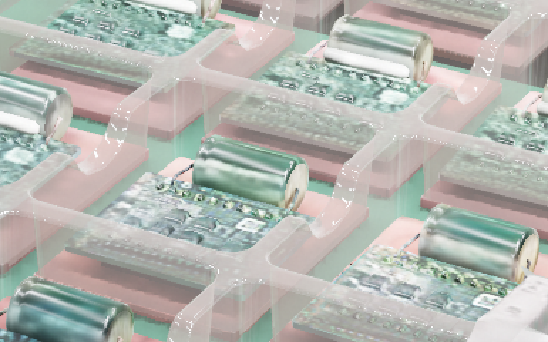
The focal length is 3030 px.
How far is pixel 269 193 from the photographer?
0.779m

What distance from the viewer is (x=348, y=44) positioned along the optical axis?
0.853 meters

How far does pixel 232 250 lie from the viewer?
758 mm

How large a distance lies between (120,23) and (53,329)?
0.590 feet

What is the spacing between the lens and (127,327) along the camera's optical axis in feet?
2.368

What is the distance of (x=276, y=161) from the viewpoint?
2.562 feet

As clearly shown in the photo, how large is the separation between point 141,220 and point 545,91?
12.7 centimetres

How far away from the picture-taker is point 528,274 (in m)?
0.718

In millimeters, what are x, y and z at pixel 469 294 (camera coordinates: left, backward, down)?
(-48, -742, 30)

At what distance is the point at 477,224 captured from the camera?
752mm

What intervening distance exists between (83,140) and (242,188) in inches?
2.51

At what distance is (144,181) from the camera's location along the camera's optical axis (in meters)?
0.790

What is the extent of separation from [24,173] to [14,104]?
0.088 feet

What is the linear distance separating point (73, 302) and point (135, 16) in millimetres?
181

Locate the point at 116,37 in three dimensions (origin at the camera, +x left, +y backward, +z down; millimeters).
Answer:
(45, -868, -38)

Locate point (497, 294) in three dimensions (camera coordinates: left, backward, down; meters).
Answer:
(-0.055, -0.741, 0.030)

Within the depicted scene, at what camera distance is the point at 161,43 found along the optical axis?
2.844 ft
